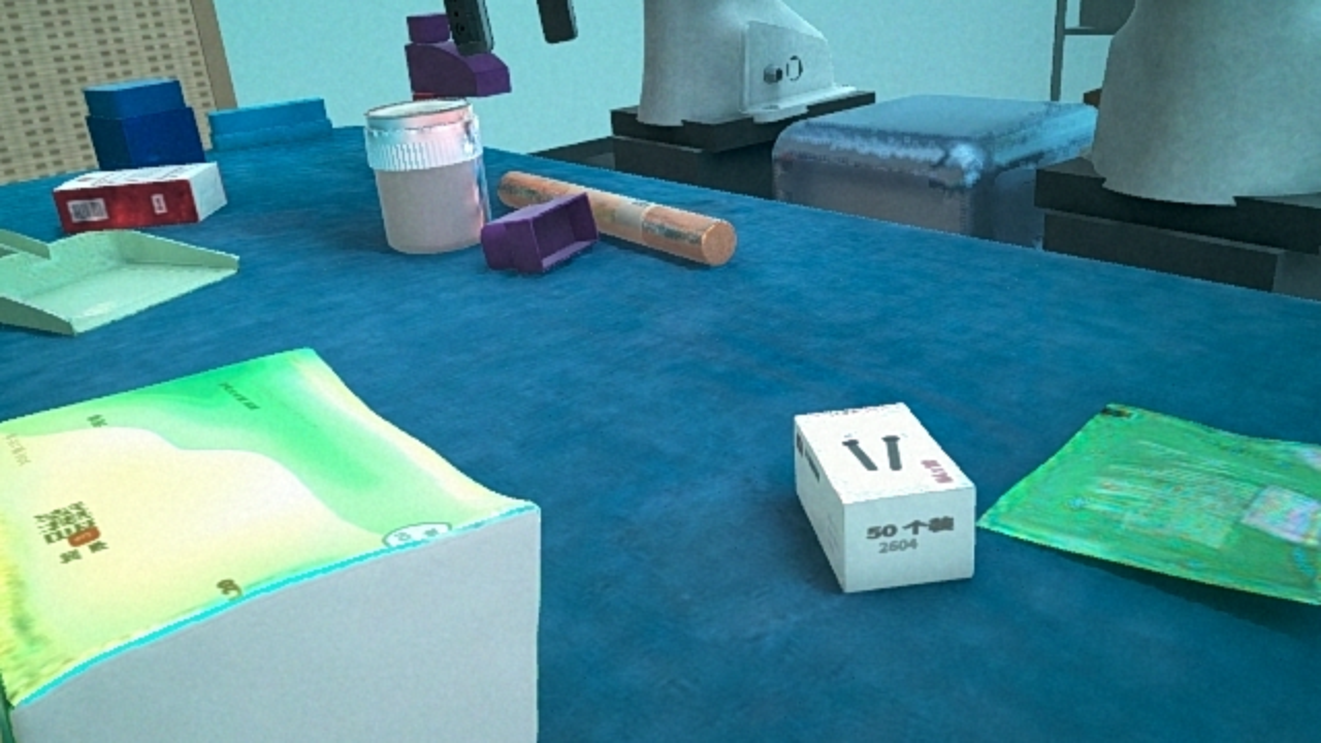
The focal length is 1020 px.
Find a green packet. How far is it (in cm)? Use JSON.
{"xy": [1161, 496], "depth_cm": 30.3}
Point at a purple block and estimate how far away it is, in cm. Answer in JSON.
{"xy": [564, 225], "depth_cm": 63.8}
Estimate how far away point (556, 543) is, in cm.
32.2
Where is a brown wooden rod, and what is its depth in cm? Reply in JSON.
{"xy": [675, 234], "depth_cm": 58.9}
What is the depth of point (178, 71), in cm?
151.8
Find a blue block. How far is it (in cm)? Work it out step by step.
Location: (294, 124)
Edge pixels: (210, 133), (325, 117)
Apparent size = sqrt((325 - 210)^2 + (133 - 117)^2) = 116 px
Physical size: about 12.3 cm
Depth = focal length * physical size / apparent size = 1020 * 12.3 / 116 = 108.2 cm
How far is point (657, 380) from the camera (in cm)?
43.6
